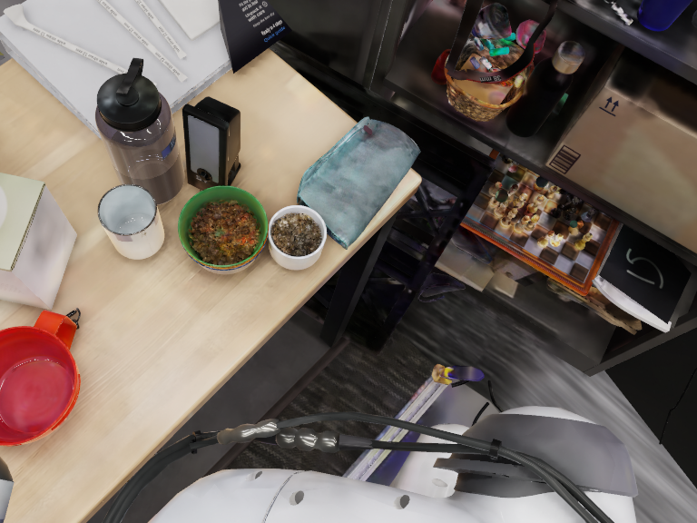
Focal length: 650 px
### Estimate the camera's range to the white mug at x=132, y=225. Tell me briefly.
The camera is 915 mm from the white mug at x=132, y=225.

### What's the camera depth reading for the red measuring bowl at x=15, y=373? Tell me briefly.
831 mm or so.

### What is the distance between the camera and pixel x=339, y=409? Tell me briefly.
Approximately 1853 mm.

### For my depth test, please say which of pixel x=670, y=348 and the green bowl at x=239, y=192 is the farther object. Tell me briefly.
Pixel x=670, y=348.

### Pixel x=661, y=514 or pixel x=262, y=54: which one is farther away from the camera? Tell me briefly.
Pixel x=661, y=514 is further.

### Pixel x=321, y=103 closer than pixel x=457, y=308?
yes

### How far is the white mug at x=132, y=225 from the green bowl at x=239, y=192? Tell me briefly.
About 160 mm, straight-line.

### Is the gap between the camera and pixel x=285, y=106 smaller than 2000 mm?
yes

